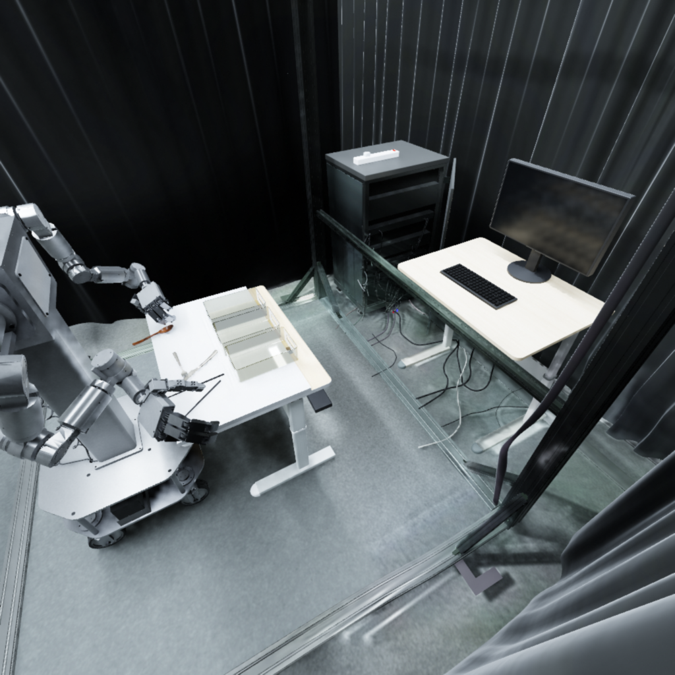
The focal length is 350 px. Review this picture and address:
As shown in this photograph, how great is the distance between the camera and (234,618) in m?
1.337

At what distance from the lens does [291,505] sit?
5.424ft

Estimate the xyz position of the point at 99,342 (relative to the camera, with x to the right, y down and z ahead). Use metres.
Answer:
(-1.726, 0.036, 2.561)

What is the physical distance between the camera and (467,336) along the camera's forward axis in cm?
142.6

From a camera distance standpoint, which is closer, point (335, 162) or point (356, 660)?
point (356, 660)

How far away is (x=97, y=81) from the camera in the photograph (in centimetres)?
180.2

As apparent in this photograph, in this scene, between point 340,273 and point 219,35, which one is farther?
point 340,273

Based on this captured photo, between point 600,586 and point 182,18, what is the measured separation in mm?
2763

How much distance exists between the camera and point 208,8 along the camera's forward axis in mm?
1832

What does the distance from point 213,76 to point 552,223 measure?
1.935 m

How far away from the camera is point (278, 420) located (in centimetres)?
201.7

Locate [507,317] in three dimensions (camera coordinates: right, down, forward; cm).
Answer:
(70.5, -8.3, 146.2)

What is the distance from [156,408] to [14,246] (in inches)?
21.72

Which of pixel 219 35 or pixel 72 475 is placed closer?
pixel 72 475

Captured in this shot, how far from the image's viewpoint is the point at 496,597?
53.97 inches

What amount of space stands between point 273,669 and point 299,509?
0.548 metres

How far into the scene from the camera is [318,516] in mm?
1613

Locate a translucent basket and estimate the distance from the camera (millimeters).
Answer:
(240, 331), 1609 millimeters
